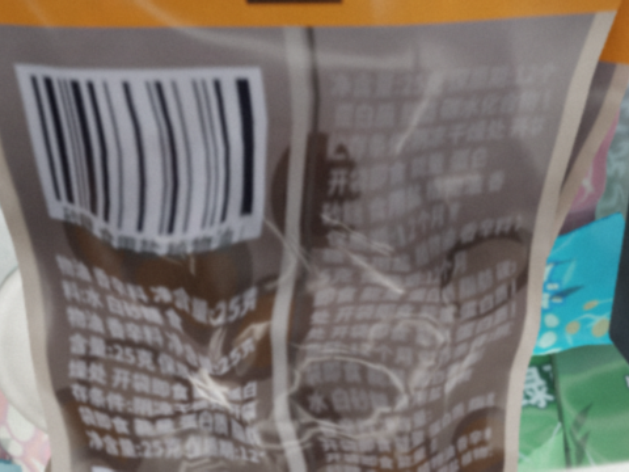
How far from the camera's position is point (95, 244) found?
87 millimetres

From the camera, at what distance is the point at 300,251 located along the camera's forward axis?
8.5 cm

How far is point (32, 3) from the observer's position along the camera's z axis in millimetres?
79

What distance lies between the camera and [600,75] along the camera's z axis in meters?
0.091

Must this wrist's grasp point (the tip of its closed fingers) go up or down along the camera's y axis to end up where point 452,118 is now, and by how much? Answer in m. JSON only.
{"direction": "up", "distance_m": 0.017}

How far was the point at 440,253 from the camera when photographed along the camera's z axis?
0.284ft

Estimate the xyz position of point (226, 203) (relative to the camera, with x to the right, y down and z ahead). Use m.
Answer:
(-0.010, -0.004, 0.083)

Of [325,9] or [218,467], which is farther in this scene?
[218,467]

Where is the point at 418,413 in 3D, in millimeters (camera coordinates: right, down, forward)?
(14, 23, 96)

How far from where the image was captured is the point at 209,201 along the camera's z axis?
8.1cm

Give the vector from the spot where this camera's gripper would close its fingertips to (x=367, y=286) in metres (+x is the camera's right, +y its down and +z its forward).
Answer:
(0.010, 0.002, 0.003)

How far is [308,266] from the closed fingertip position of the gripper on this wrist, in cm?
0.3

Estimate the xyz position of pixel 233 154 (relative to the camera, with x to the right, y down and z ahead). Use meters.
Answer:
(-0.009, -0.009, 0.083)

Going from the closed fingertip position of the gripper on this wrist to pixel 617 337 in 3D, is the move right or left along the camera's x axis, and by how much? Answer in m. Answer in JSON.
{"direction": "right", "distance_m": 0.040}

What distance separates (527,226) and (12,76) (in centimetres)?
6.3

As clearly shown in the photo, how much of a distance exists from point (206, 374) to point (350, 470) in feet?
0.094

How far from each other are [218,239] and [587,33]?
46 mm

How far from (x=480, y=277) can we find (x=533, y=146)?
17mm

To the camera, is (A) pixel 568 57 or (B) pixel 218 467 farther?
(B) pixel 218 467

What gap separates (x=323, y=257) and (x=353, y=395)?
2.2 cm

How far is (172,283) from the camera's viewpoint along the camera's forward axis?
84 millimetres

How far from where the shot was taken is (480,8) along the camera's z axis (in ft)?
0.250

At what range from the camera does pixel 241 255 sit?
0.083 meters
